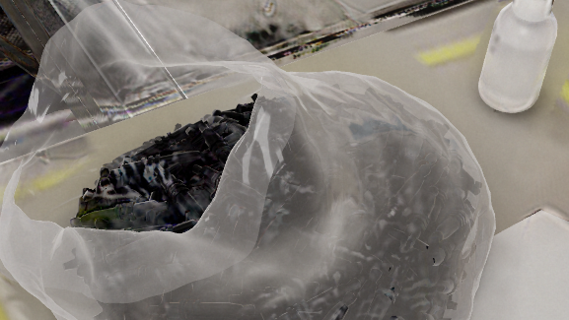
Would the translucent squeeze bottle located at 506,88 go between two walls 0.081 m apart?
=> Yes.
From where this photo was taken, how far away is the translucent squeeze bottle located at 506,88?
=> Around 1.116 m.
